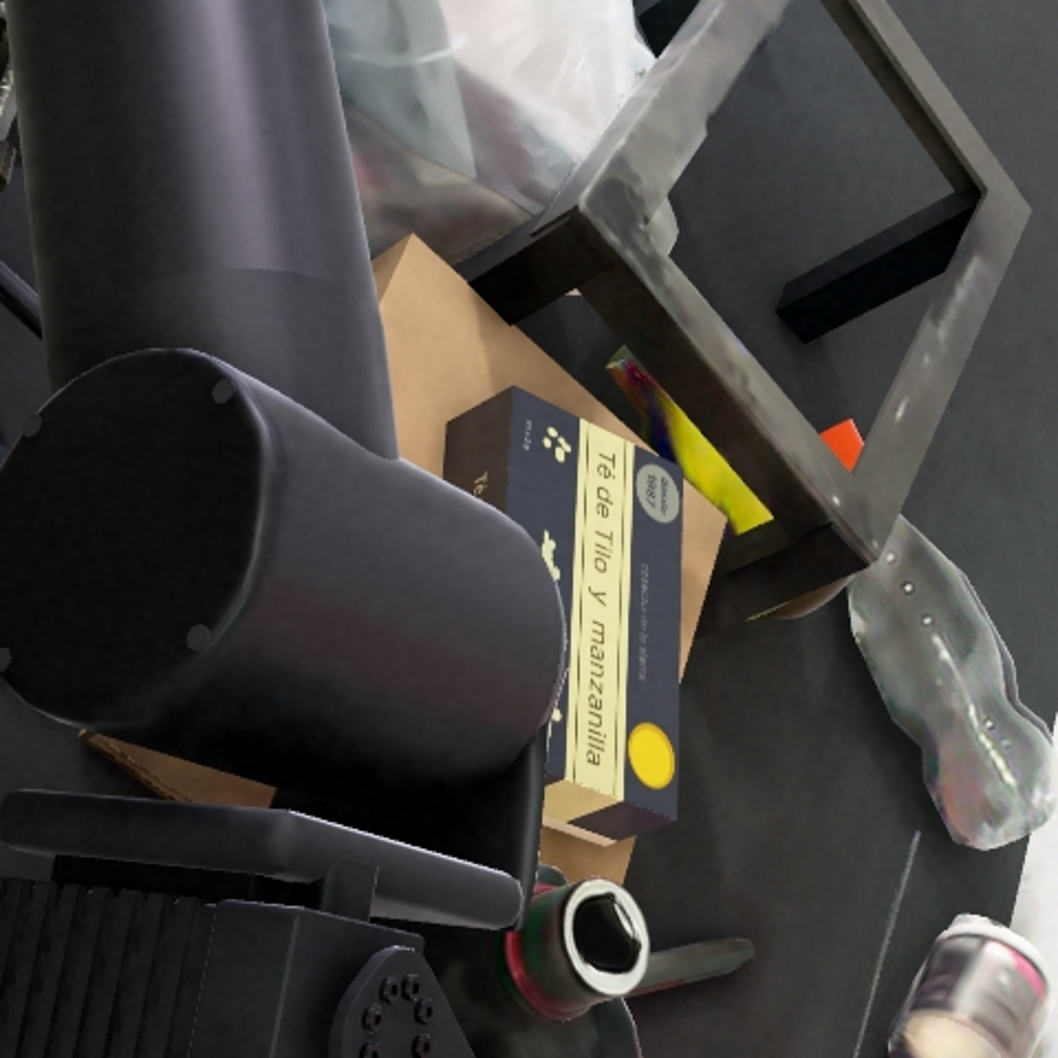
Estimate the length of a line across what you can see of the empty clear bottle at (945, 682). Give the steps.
Real span ≈ 6.8 cm
Edge pixels: (888, 711), (1007, 652)
Span in the image = sqrt((1007 - 888)^2 + (711 - 652)^2) = 133 px
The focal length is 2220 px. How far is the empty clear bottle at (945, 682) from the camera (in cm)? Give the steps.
Depth = focal length * real span / span in the image = 2220 * 6.8 / 133 = 113.5 cm
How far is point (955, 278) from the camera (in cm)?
106.5
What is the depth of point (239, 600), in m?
0.418
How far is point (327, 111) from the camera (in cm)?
51.0
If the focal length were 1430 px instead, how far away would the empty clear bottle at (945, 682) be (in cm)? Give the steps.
Depth = focal length * real span / span in the image = 1430 * 6.8 / 133 = 73.1 cm
